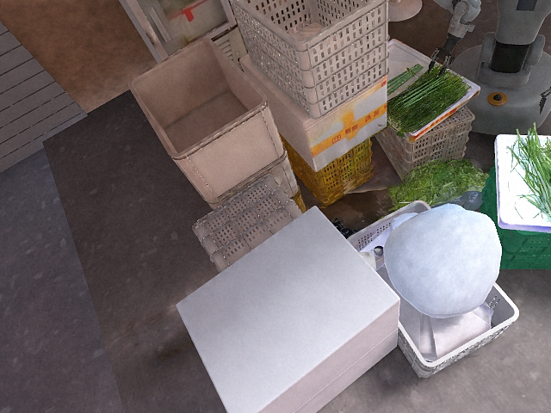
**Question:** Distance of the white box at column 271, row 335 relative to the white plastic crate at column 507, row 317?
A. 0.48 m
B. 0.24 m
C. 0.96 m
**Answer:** C. 0.96 m

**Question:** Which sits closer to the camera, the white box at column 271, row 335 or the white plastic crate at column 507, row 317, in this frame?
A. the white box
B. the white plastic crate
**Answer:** A. the white box

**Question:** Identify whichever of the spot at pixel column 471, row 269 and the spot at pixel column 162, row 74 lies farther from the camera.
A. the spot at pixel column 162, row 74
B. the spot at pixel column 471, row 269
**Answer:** A. the spot at pixel column 162, row 74

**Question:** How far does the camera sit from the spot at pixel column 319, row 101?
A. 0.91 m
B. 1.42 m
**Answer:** B. 1.42 m

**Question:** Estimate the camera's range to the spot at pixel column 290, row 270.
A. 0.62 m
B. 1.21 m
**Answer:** B. 1.21 m

